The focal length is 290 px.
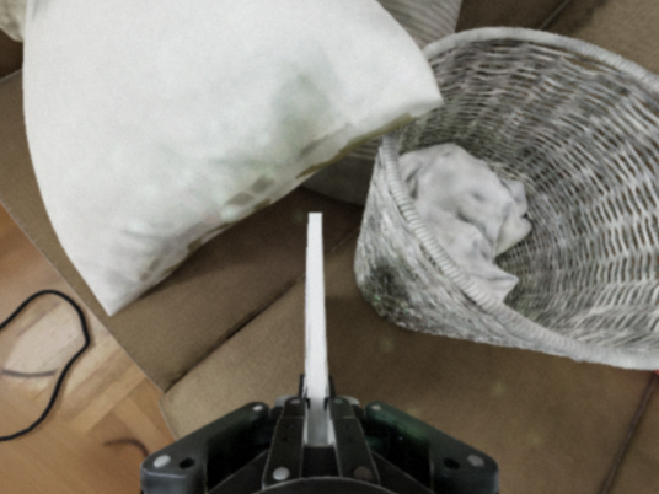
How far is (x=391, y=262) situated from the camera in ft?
0.838

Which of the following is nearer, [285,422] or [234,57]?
[285,422]

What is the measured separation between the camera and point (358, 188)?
0.419 meters

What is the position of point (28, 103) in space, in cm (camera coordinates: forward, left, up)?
(25.9, 28.3, 13.4)

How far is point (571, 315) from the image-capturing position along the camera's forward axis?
11.45 inches

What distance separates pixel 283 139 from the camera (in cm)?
21.7

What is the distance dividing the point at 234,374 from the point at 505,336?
32.2 cm

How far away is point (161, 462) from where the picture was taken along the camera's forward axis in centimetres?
9.8

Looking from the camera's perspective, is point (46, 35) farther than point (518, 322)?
Yes

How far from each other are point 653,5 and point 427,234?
0.400m

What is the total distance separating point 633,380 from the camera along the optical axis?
511mm

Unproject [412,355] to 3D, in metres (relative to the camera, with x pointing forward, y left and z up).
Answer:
(0.424, -0.118, -0.157)

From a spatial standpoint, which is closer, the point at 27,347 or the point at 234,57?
the point at 234,57

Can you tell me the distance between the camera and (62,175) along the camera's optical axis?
26.1 cm

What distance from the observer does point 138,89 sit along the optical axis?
0.209 metres

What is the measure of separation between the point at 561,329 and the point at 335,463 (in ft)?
0.875

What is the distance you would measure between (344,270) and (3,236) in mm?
1004
